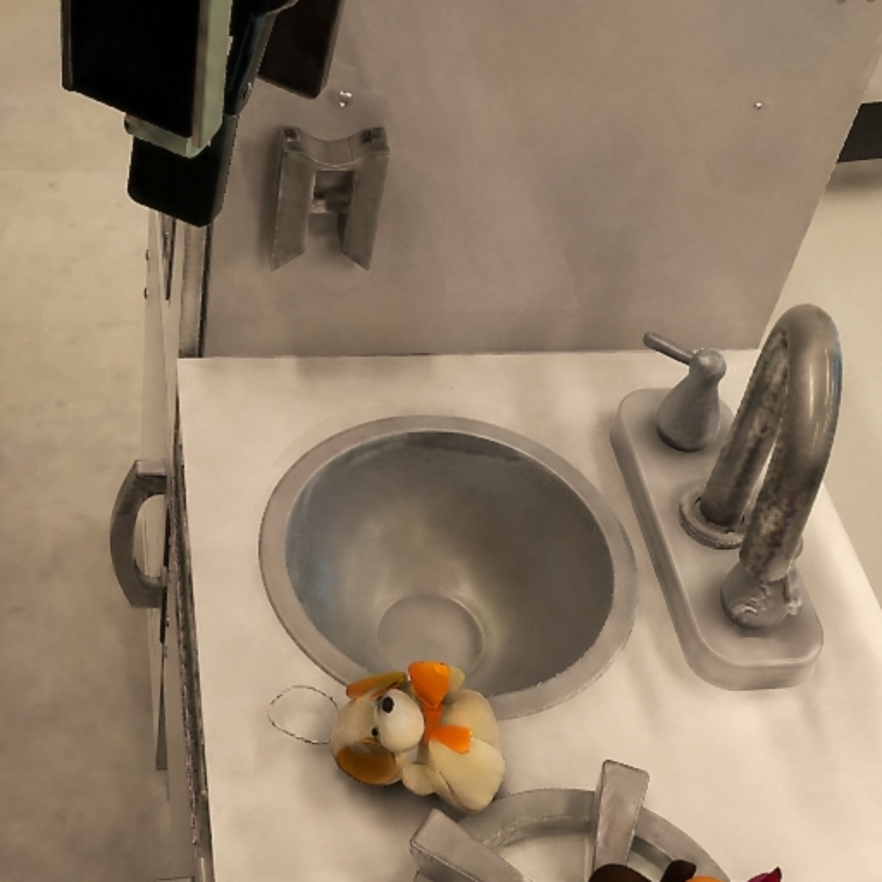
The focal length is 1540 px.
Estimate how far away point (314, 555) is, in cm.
70.0
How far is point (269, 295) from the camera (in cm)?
71.1
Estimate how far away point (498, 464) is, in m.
0.726
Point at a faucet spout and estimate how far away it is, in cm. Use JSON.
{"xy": [788, 421], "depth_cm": 54.2}
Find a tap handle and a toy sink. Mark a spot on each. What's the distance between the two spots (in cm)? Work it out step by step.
Tap handle: at (688, 424), depth: about 69.7 cm
Toy sink: at (419, 496), depth: about 73.4 cm
Gap in the image plane: about 12.8 cm
Depth gap = 73.4 - 69.7 = 3.7 cm
Total distance = sqrt(gap in the image plane^2 + depth gap^2) = sqrt(12.8^2 + 3.7^2) = 13.3 cm
